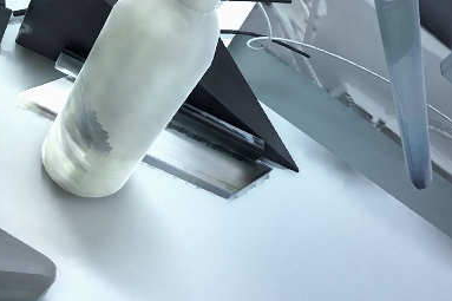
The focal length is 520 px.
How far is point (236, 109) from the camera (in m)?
0.517
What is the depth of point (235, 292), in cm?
42.6
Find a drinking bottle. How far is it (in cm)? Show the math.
Pixel: (100, 141)
Endpoints: (92, 48), (187, 97)
Apparent size = √((187 - 92)² + (97 - 48)²) = 107 px
Actual size ≈ 6.9 cm
Distance = focal length · actual size / apparent size = 520 · 6.9 / 107 = 33.5 cm
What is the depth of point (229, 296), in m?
0.420
